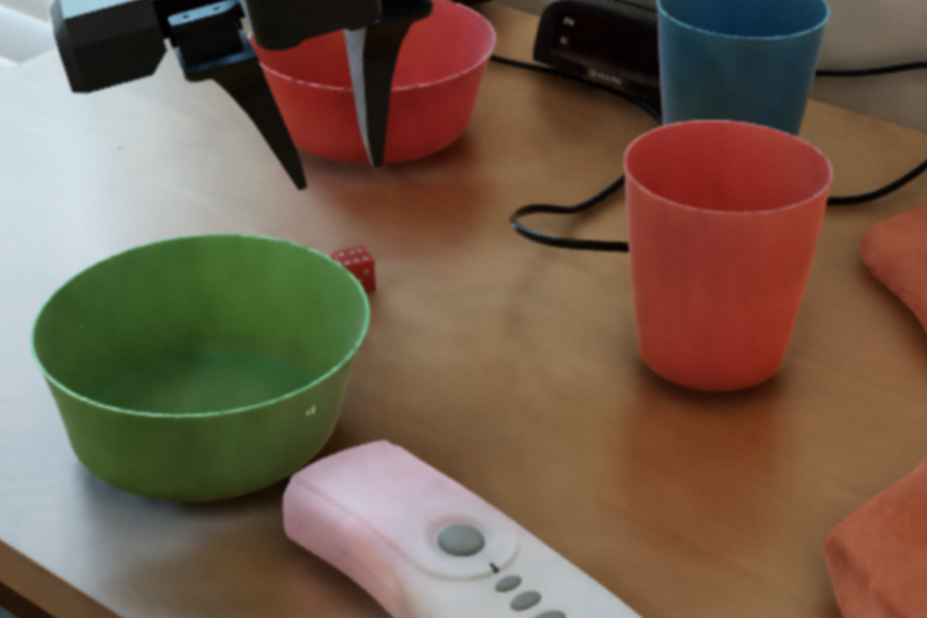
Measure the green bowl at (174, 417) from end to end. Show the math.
True size: about 11.6 cm
Edges: (38, 367), (351, 367)
Size in pixels = 351 - 38 = 313 px
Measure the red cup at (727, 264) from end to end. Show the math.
True size: about 10.6 cm
Edges: (727, 120), (727, 390)
Size in pixels = 390 - 120 = 270 px
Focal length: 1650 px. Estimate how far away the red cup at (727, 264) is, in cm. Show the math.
Distance from the camera = focal length * true size / size in pixels = 1650 * 10.6 / 270 = 64.8 cm
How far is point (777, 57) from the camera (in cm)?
71.3
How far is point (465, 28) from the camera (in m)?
0.830
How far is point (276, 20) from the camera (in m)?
0.583
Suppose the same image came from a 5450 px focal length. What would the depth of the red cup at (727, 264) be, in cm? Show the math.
Distance from the camera = focal length * true size / size in pixels = 5450 * 10.6 / 270 = 214.0 cm
